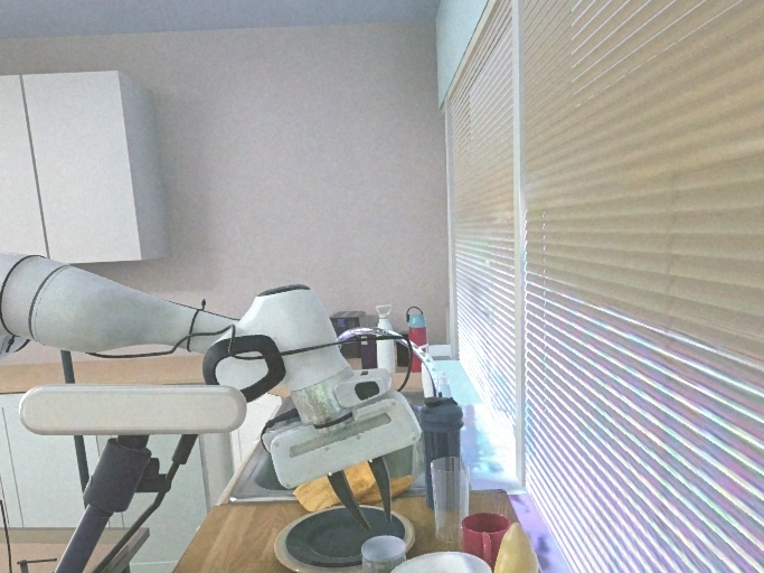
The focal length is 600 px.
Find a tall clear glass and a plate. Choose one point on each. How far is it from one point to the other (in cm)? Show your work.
Tall clear glass: pixel (443, 479), depth ~ 109.8 cm
Plate: pixel (279, 550), depth ~ 108.6 cm
Gap across the image ~ 32.1 cm
Depth gap = 109.8 - 108.6 = 1.2 cm
Distance = sqrt(gap across the image**2 + depth gap**2) = sqrt(32.1**2 + 1.2**2) = 32.1 cm
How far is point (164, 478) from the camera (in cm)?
37.1
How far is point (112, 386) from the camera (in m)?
0.351
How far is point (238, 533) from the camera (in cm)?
120.3
